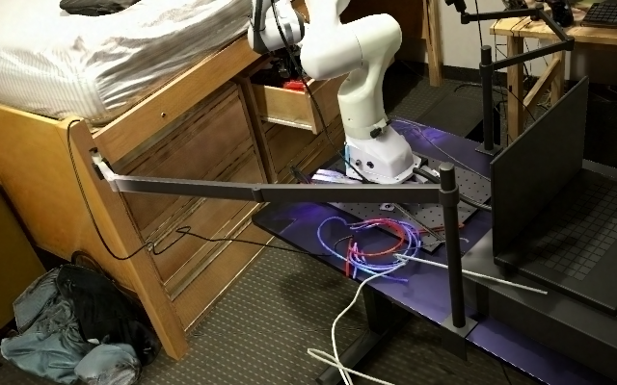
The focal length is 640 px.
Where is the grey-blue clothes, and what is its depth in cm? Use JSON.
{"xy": [41, 336], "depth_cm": 245.8}
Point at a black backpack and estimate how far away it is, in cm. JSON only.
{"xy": [89, 298], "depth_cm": 232.6}
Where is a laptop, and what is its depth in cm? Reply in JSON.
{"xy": [558, 243], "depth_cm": 128.9}
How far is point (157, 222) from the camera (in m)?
2.20
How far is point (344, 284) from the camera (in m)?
2.51
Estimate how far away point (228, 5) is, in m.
2.15
